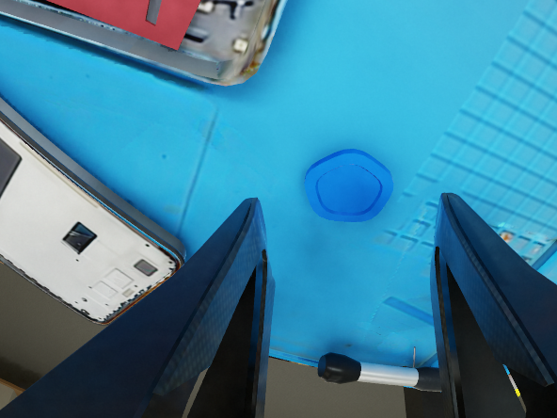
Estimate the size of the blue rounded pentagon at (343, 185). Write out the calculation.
Actual size ~ 2.6 cm
Edges: (305, 185), (393, 185)
Apparent size = 393 - 305 = 88 px
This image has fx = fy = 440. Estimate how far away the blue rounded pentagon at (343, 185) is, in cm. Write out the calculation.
Distance from the camera = focal length * actual size / apparent size = 440 * 2.6 / 88 = 13.0 cm
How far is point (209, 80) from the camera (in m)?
0.100
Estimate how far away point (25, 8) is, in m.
0.092
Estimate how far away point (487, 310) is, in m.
0.062
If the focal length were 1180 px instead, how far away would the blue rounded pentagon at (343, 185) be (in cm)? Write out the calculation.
Distance from the camera = focal length * actual size / apparent size = 1180 * 2.6 / 88 = 34.9 cm
